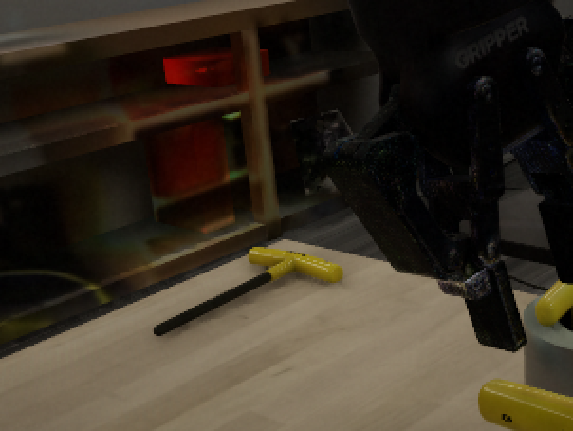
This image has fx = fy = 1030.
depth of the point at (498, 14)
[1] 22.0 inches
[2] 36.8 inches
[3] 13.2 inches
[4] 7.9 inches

3

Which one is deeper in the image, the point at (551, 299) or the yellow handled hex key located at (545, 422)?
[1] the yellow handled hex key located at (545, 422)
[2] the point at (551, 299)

2

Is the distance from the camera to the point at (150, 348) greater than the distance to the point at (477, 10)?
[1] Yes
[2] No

1

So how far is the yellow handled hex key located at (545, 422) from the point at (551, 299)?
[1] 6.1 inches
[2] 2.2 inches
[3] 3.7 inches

1

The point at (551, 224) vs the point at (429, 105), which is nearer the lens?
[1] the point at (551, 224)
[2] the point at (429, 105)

2

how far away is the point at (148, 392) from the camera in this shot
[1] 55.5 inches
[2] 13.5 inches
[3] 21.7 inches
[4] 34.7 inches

4

